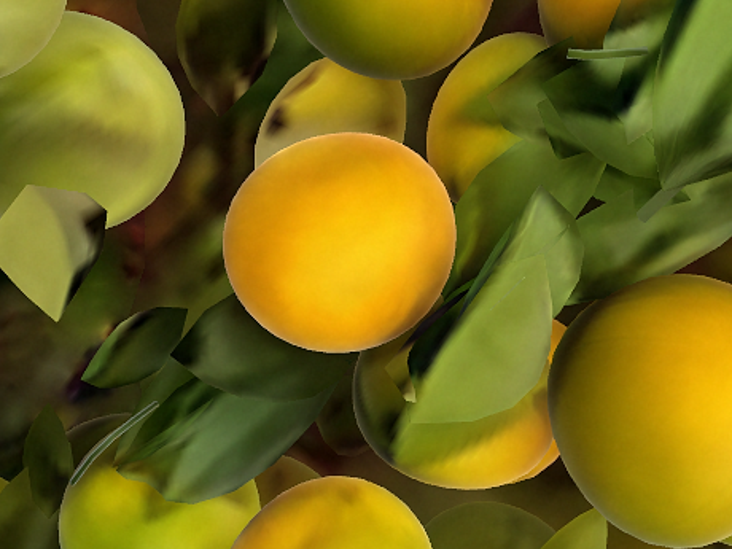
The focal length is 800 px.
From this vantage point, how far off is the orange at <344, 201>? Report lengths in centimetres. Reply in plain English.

Roughly 16.2 centimeters from the viewpoint.

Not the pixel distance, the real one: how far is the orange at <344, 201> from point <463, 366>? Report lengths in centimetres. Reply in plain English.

Estimated: 4.4 centimeters.

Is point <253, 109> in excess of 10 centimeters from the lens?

Yes.

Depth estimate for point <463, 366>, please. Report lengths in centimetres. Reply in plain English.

It's 17.4 centimeters away.

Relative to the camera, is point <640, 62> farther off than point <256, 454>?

No.

